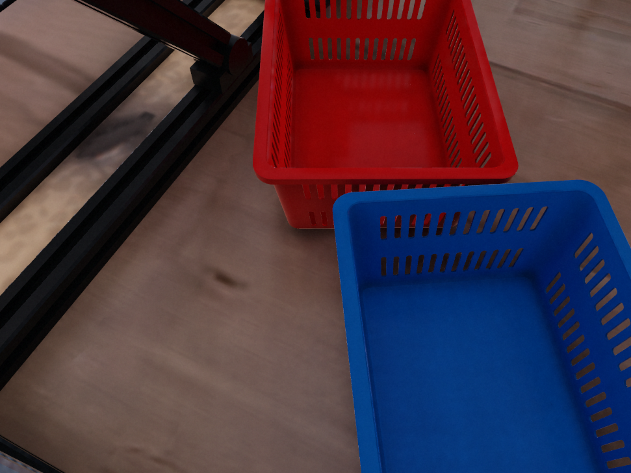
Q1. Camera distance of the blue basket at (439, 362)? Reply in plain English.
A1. The blue basket at (439, 362) is at a depth of 0.239 m.

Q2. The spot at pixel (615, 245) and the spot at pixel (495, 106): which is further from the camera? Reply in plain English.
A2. Ranking the spot at pixel (615, 245) and the spot at pixel (495, 106) by depth, the farther comes out as the spot at pixel (495, 106).

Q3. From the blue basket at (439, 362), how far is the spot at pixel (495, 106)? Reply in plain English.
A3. The 3D distance between the blue basket at (439, 362) and the spot at pixel (495, 106) comes to 0.123 m.

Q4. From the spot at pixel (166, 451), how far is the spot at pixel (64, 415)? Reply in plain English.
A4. Going straight from the spot at pixel (166, 451) to the spot at pixel (64, 415) covers 0.048 m.

